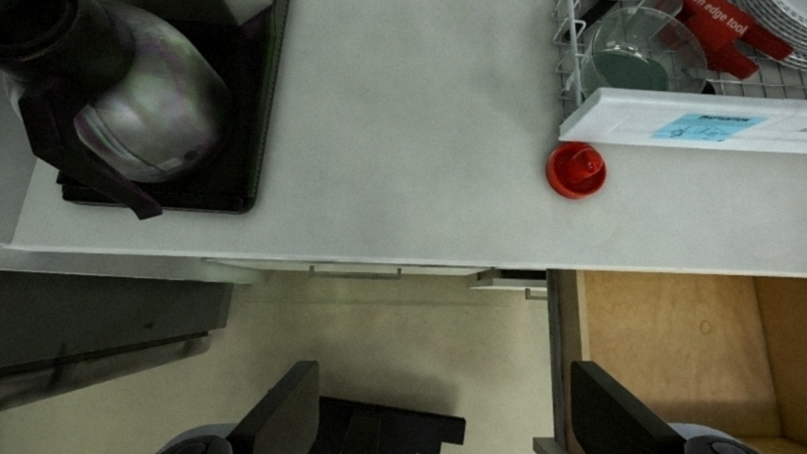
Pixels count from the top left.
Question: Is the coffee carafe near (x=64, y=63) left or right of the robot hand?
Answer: left

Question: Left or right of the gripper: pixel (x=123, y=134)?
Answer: left

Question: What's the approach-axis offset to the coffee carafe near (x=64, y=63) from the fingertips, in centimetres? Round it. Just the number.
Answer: 15

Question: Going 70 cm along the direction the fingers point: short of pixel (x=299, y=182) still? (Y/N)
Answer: N.

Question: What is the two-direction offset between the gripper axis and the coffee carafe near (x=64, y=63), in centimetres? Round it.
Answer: 28 left and 17 up

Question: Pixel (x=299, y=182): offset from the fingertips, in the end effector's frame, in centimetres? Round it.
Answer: 17 left, 10 up and 32 forward

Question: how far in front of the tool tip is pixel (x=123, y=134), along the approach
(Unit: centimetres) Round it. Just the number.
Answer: 20

